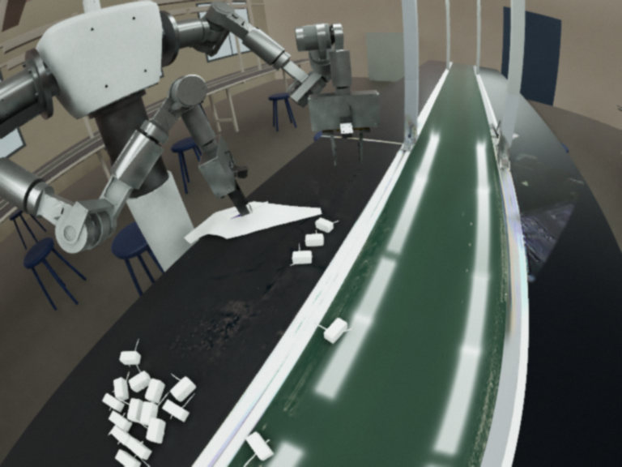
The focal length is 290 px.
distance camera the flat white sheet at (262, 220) approx. 719 millimetres
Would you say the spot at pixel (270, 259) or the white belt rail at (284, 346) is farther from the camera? the spot at pixel (270, 259)
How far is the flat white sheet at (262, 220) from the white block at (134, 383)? approx. 480 millimetres
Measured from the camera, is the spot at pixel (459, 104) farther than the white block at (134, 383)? yes
